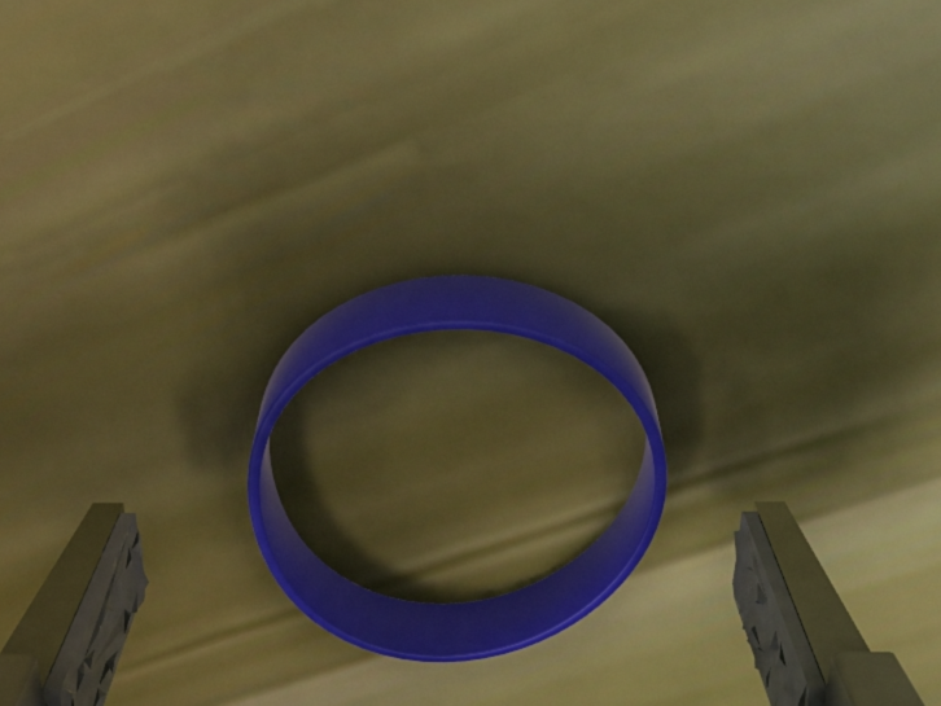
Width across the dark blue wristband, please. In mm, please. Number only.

62

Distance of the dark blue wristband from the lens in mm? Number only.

208

